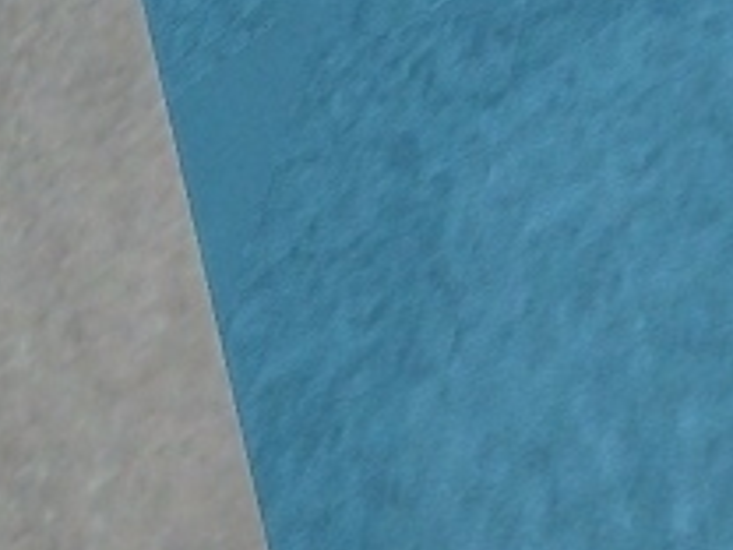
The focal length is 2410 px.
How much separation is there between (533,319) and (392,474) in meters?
0.073

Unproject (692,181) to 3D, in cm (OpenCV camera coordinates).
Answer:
(11.2, -3.2, 82.2)

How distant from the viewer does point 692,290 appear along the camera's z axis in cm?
79.8

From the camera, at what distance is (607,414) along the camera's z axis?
2.605ft

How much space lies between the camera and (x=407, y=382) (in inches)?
33.71

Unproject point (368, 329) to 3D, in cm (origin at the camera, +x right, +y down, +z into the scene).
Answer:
(0.1, 2.0, 88.1)

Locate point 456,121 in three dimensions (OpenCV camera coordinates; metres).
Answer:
(0.034, -0.058, 0.908)

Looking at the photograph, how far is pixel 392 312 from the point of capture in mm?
878

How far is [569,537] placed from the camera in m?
0.779

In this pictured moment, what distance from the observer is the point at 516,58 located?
90.5 cm

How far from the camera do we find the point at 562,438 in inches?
31.53

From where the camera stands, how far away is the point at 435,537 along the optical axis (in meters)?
0.813

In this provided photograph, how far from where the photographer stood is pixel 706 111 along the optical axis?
83.4 cm
